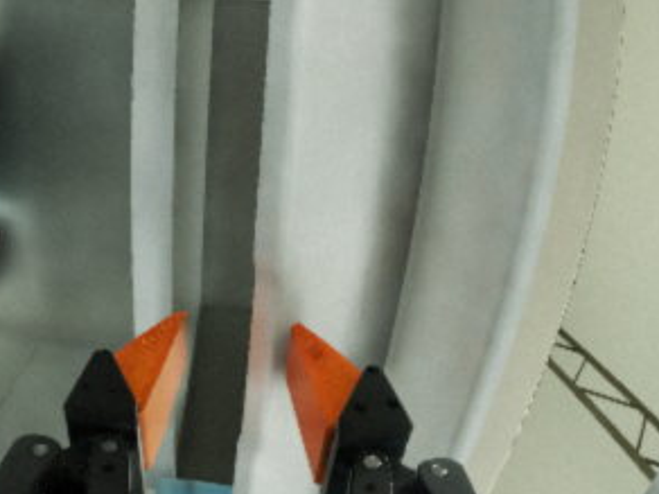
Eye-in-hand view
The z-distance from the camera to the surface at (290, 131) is 15.1 cm.
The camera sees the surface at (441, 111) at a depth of 22.9 cm.
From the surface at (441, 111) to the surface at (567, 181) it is 8.6 cm.
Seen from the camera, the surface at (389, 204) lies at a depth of 22.4 cm.
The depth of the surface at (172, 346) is 16.3 cm.
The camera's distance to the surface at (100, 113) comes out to 44.9 cm.
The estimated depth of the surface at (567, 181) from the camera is 15.7 cm.
